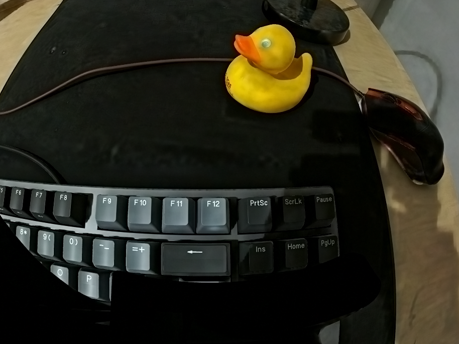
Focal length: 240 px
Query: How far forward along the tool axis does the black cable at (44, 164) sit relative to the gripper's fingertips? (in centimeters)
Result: Around 9.0 cm.
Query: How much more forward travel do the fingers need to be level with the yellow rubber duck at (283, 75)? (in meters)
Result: Around 0.118 m.
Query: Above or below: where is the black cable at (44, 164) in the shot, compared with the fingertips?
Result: Above.
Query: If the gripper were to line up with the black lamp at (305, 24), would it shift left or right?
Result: Right.
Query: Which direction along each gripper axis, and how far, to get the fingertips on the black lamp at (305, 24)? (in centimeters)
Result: Right: 11.8 cm, up: 18.9 cm, forward: 17.2 cm.
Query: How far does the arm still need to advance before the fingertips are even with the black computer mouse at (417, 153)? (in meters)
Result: Around 0.085 m.
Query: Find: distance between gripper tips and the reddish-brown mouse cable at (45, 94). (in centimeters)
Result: Around 22.7 cm.
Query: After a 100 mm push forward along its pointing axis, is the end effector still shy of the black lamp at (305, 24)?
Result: Yes.
